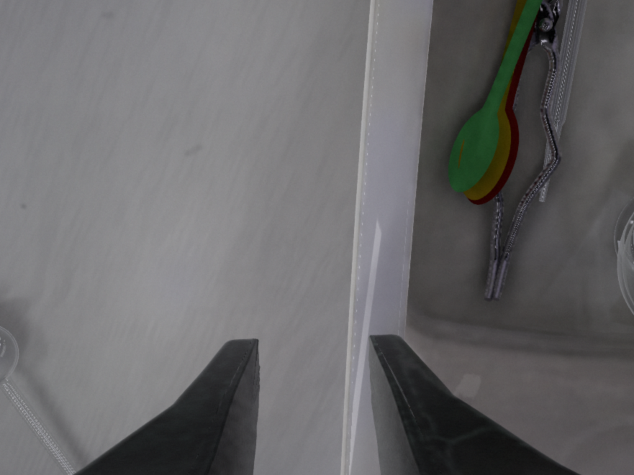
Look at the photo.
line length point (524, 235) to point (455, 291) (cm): 4
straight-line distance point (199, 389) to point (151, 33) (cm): 27
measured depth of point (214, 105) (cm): 36
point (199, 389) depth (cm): 12
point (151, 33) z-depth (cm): 36
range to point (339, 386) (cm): 39
